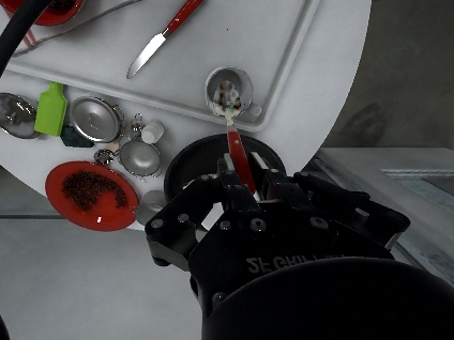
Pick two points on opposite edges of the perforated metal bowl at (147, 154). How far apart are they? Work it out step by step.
Physical span ~ 9.8 cm
Opposite edges: (120, 151), (160, 164)
Span in pixels = sqrt((160 - 120)**2 + (164 - 151)**2) = 42 px
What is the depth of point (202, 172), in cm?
47.7
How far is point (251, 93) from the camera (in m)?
0.29
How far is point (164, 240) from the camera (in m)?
0.08
